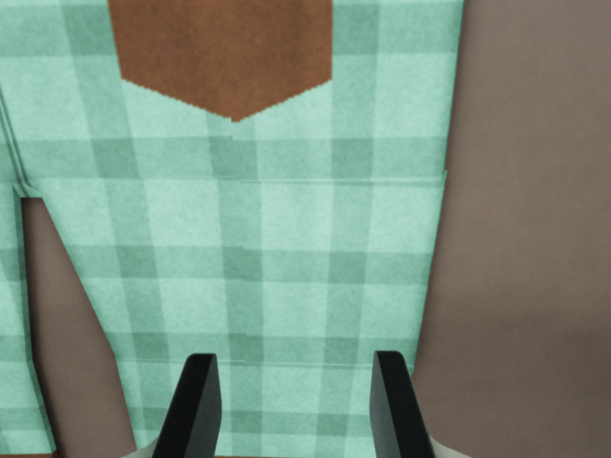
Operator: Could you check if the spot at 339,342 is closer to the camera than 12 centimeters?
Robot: No.
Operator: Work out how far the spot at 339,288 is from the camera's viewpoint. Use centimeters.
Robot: 16.7
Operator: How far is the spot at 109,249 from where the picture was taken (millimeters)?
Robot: 159
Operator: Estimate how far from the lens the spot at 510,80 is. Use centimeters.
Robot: 14.1
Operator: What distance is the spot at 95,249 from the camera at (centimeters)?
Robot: 15.9
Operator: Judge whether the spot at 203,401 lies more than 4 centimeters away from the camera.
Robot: Yes.
